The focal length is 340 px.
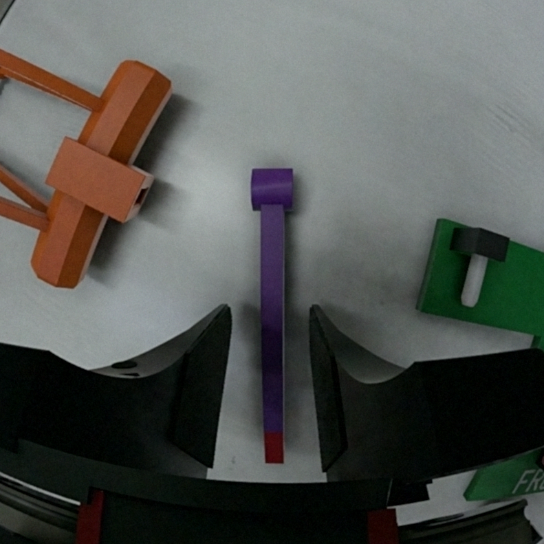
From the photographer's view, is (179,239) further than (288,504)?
Yes

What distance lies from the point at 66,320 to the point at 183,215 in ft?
0.323

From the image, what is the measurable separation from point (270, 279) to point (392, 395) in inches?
4.27

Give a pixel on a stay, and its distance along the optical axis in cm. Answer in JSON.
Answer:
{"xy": [276, 184], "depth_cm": 13.8}

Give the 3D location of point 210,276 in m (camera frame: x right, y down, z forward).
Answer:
(-0.031, 0.002, 0.166)

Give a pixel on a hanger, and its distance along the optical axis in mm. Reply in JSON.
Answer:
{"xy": [83, 192], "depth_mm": 124}

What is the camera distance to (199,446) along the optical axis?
0.313 feet

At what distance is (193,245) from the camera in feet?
0.539

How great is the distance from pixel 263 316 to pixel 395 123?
0.116 meters

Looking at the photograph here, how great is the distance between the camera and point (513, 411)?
2.7cm

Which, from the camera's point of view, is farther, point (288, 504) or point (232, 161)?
point (232, 161)

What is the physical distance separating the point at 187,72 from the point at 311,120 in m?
0.072

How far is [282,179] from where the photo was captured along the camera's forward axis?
13.8cm

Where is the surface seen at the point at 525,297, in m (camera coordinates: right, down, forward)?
(0.140, 0.015, 0.148)

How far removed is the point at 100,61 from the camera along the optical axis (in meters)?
0.155

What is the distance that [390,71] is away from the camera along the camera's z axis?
147 mm

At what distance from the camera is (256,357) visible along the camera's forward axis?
0.169m

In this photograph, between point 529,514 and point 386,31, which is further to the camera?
point 529,514

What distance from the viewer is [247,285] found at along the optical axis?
0.541 ft
